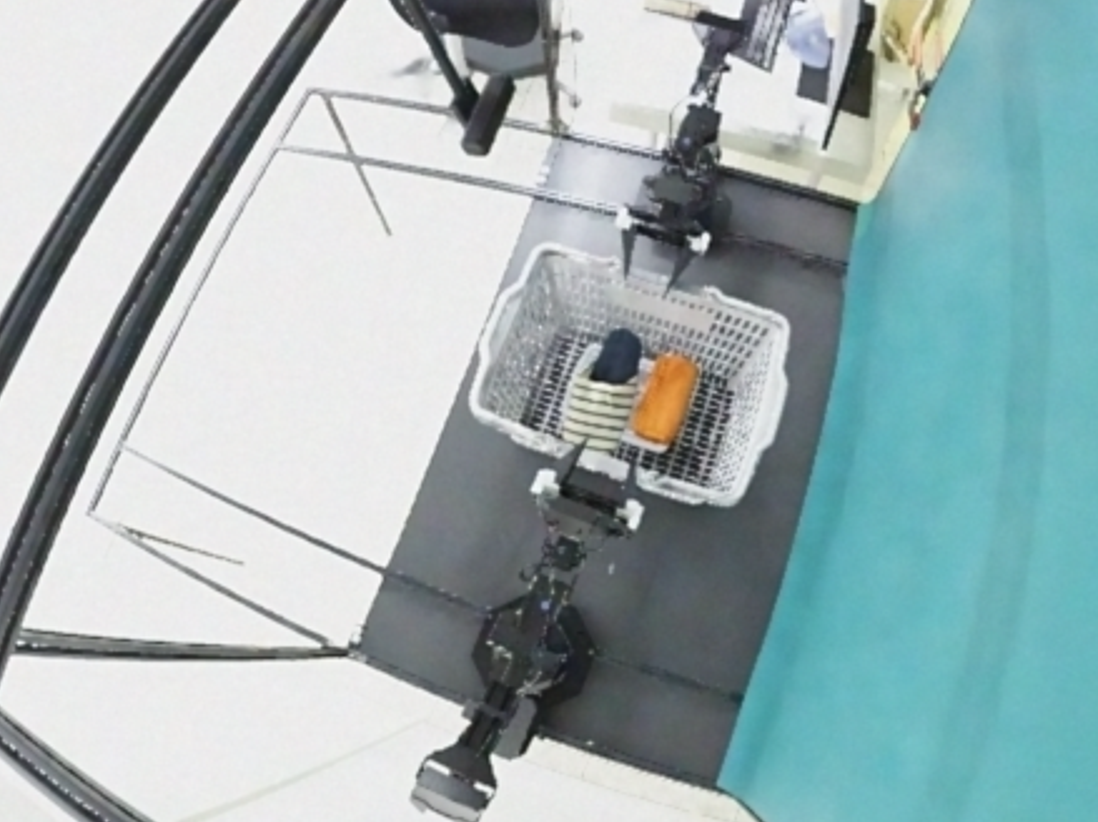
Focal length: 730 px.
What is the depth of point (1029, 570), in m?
0.435
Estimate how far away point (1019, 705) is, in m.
0.371
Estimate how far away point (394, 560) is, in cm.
130.8
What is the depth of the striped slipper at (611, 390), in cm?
129.2
